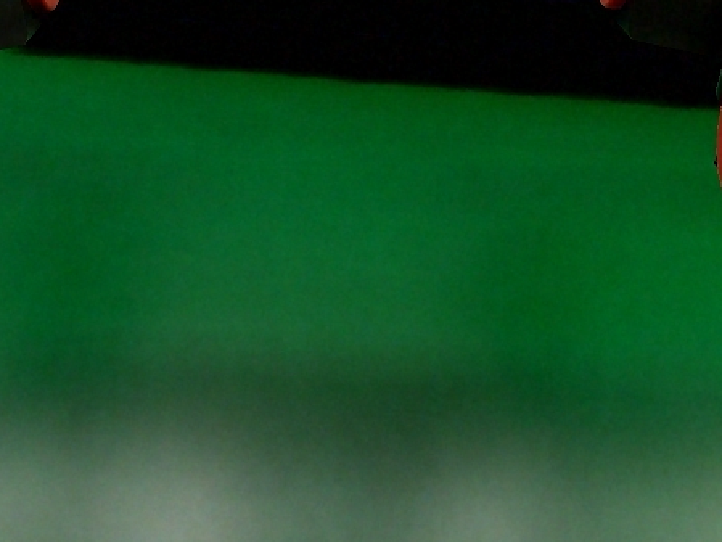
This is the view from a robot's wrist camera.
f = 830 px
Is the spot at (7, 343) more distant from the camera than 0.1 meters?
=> Yes.
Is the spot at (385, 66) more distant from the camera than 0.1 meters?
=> Yes.
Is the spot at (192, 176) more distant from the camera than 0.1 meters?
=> Yes.
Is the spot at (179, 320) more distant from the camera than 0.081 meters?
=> Yes.
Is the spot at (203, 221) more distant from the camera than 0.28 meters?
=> No.
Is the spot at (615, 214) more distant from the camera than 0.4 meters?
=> No.
